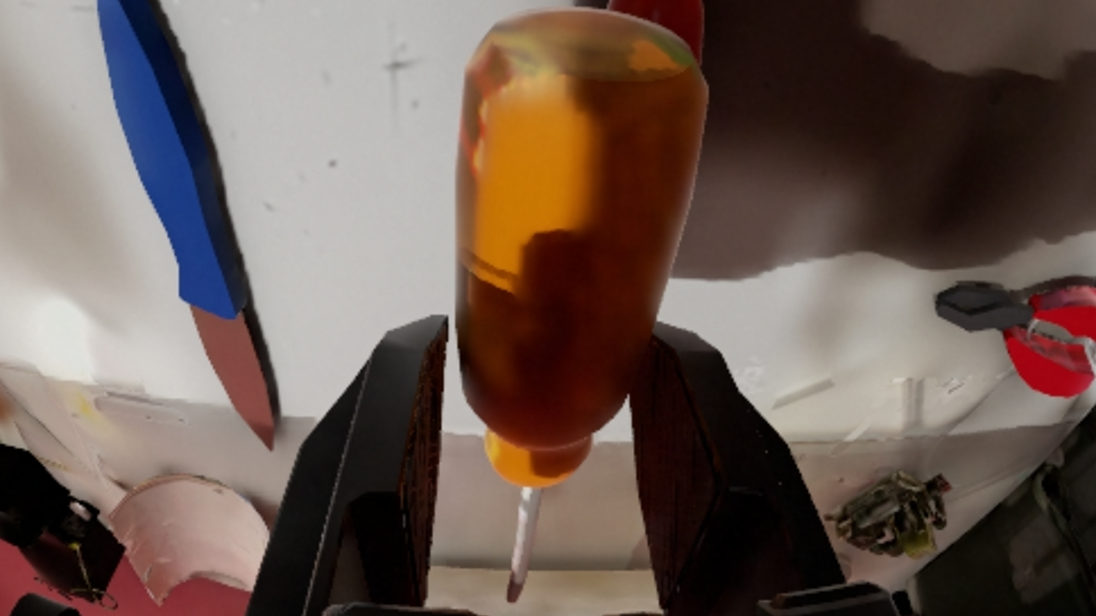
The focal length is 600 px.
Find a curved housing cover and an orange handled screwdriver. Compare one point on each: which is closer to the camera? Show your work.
Curved housing cover: at (232, 549), depth: about 34.7 cm
Orange handled screwdriver: at (619, 121), depth: about 5.3 cm
Comparison: 5.3 < 34.7
Closer to the camera: orange handled screwdriver
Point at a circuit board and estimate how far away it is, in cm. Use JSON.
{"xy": [882, 501], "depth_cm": 25.4}
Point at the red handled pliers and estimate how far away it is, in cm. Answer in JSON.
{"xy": [995, 309], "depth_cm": 15.7}
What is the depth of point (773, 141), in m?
0.144
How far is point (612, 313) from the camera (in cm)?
7.1
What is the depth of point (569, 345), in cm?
7.4
